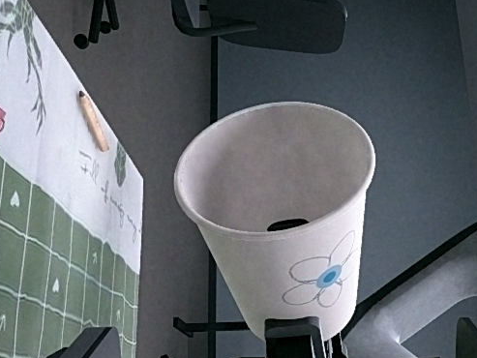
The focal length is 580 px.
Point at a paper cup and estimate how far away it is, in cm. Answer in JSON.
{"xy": [256, 144], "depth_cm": 24.4}
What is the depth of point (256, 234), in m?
0.181
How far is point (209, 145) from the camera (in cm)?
23.1
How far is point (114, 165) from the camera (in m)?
0.749
